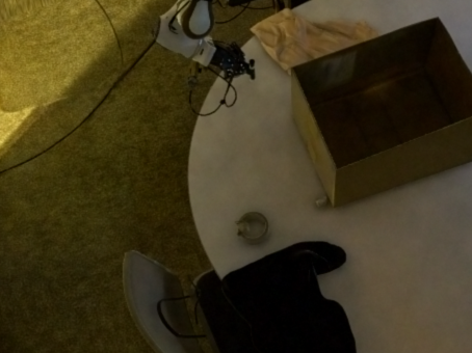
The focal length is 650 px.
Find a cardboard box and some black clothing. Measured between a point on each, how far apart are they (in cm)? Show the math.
Cardboard box: at (343, 135), depth ≈ 209.2 cm
Black clothing: at (316, 338), depth ≈ 178.6 cm
Difference across the image ≈ 63.0 cm
Depth difference = 209.2 - 178.6 = 30.6 cm
Total distance = sqrt(difference across the image^2 + depth difference^2) = sqrt(63.0^2 + 30.6^2) = 70.0 cm
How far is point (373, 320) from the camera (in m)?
1.90
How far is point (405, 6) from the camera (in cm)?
222.3
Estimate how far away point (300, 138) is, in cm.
212.4
